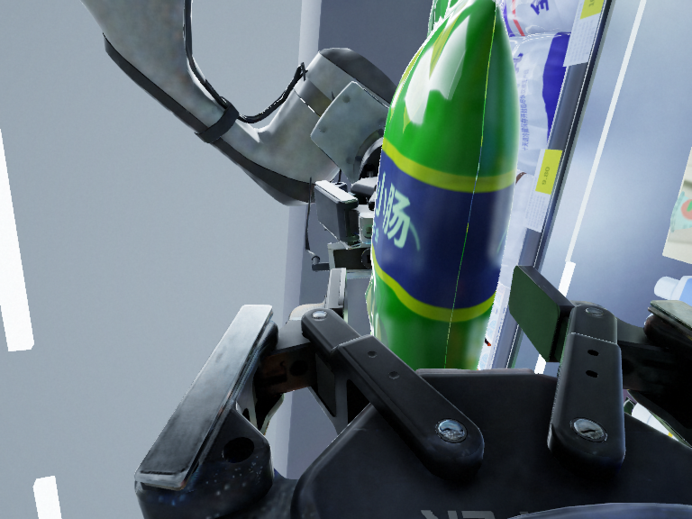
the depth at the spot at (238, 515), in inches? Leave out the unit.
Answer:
2.8
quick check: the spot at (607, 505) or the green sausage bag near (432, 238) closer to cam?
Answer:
spot at (607, 505)
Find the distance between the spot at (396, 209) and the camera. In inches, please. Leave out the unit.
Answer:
5.0
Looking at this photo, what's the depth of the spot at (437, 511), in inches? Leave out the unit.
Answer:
2.5
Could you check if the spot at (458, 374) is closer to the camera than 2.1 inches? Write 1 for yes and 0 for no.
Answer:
0
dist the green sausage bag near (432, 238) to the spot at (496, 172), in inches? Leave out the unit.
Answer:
1.0
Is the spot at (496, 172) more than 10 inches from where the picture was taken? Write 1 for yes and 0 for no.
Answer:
0
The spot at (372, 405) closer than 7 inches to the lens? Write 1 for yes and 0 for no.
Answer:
1
